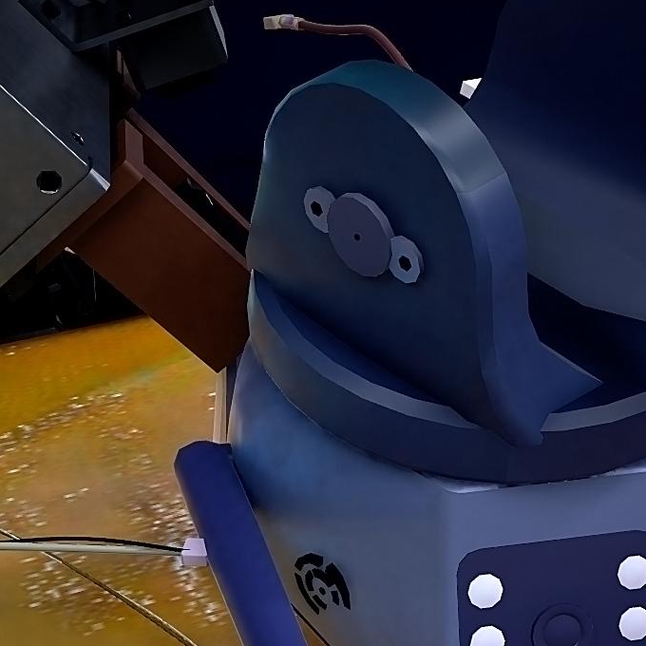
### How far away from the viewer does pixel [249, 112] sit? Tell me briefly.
Measured from the camera, pixel [249, 112] is 147.6 centimetres away.

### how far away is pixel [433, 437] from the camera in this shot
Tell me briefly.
Pixel [433, 437] appears at a camera distance of 39.2 centimetres.

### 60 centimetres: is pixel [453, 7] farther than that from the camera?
Yes.

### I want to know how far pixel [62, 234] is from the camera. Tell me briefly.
The camera sees pixel [62, 234] at a depth of 47.2 centimetres.

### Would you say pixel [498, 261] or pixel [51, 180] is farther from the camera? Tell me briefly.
Between pixel [498, 261] and pixel [51, 180], the more distant from the lens is pixel [51, 180].

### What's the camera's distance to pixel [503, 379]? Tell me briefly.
Relative to the camera, pixel [503, 379] sits at a depth of 38.0 centimetres.

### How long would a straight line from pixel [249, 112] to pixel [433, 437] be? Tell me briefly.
The direct distance between pixel [249, 112] and pixel [433, 437] works out to 110.1 centimetres.

